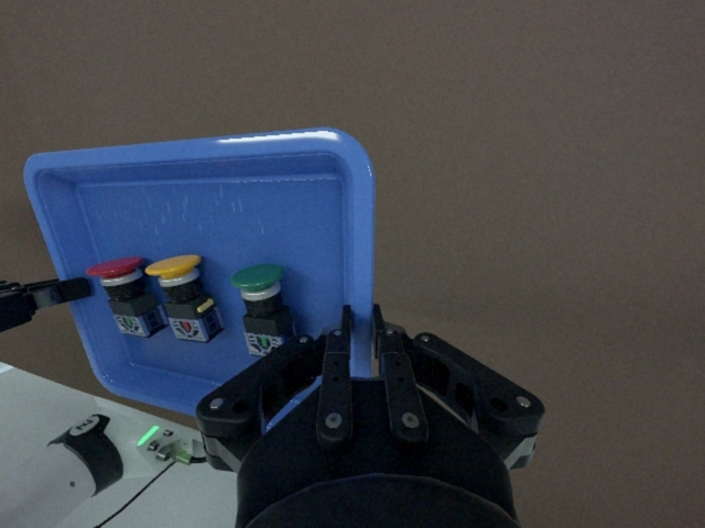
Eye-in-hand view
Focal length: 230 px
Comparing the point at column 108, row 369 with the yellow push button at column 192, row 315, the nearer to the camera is the yellow push button at column 192, row 315.
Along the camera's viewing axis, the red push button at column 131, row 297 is 224mm out.
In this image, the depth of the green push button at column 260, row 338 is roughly 192mm.
